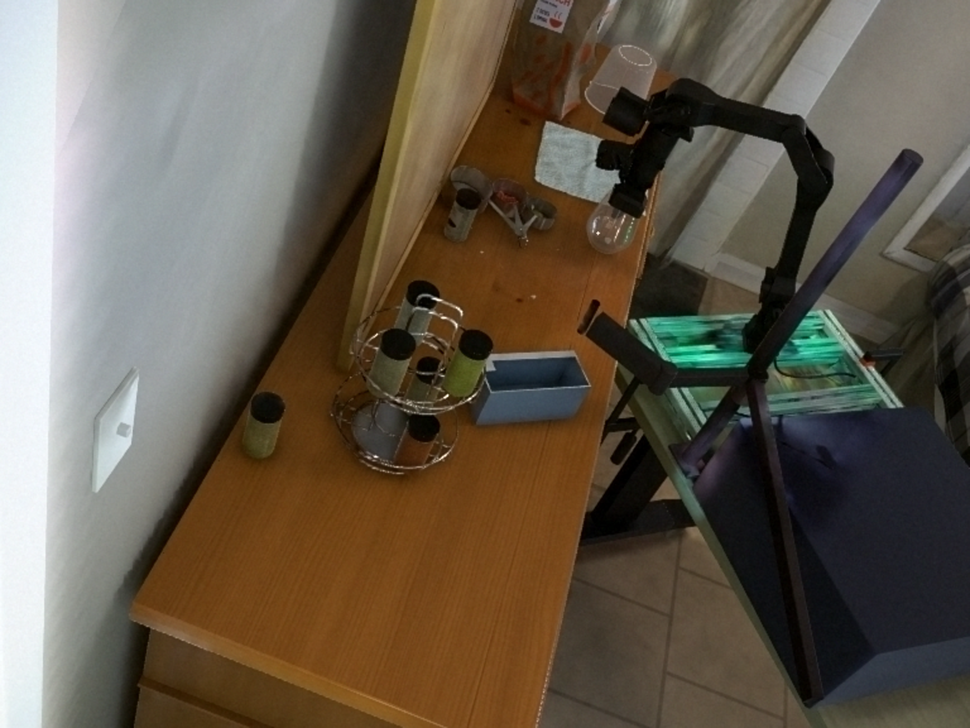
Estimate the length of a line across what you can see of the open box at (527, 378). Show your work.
Real size ≈ 10.3 cm
Edges: (526, 352), (530, 420)
Size in the image = √((530 - 526)² + (420 - 352)²) = 68 px
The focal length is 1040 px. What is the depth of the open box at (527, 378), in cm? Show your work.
Depth = focal length × real size / size in the image = 1040 × 10.3 / 68 = 157.5 cm
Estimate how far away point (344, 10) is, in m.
1.163
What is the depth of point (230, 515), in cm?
130.6
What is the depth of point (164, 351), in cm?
98.6
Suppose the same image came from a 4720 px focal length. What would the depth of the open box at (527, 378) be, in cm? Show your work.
Depth = focal length × real size / size in the image = 4720 × 10.3 / 68 = 714.9 cm
